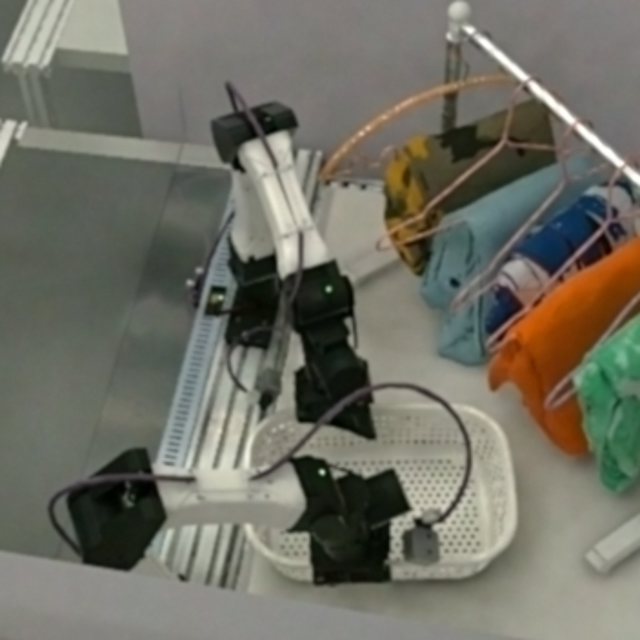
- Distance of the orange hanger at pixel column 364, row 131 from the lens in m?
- 1.96 m.
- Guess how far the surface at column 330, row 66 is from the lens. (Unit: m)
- 2.25 m.
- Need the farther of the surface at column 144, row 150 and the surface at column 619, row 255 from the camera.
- The surface at column 144, row 150.
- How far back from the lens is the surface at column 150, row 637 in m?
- 1.01 m.
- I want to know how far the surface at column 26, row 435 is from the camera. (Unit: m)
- 2.08 m.
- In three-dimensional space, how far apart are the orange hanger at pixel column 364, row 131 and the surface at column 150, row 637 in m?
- 1.08 m.
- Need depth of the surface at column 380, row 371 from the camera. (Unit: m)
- 2.14 m.
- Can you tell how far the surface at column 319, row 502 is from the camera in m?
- 1.61 m.
